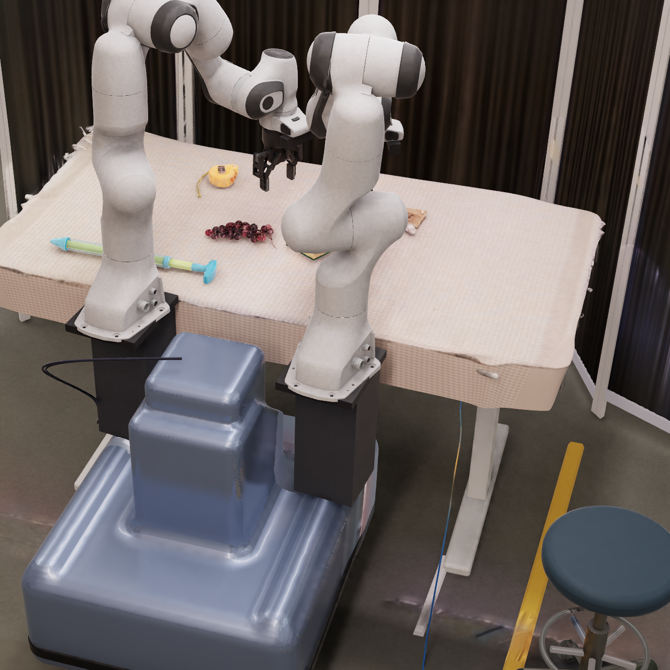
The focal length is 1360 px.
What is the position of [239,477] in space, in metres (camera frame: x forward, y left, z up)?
(2.794, 0.197, -0.293)

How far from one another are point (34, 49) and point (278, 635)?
1.900m

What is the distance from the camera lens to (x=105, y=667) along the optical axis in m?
2.910

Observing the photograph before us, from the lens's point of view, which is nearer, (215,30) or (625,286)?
(215,30)

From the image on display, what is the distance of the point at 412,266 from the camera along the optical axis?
10.525ft

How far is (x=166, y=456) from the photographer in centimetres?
279.7

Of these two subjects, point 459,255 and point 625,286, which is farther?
point 625,286

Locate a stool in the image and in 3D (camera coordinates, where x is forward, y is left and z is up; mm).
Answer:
[607,549], at (2822, -567, -447)

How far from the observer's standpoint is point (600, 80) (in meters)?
3.721

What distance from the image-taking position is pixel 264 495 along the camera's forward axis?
9.883 ft

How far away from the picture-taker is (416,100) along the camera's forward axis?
389.1cm

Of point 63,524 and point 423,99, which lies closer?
point 63,524

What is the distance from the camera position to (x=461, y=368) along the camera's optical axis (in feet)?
9.678

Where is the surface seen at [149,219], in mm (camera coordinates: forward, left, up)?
(2874, 393, 246)

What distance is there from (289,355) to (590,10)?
141.6 cm

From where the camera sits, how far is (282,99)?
9.995 ft

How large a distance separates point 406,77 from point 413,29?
133.7 centimetres

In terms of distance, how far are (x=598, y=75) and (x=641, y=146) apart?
37.1 cm
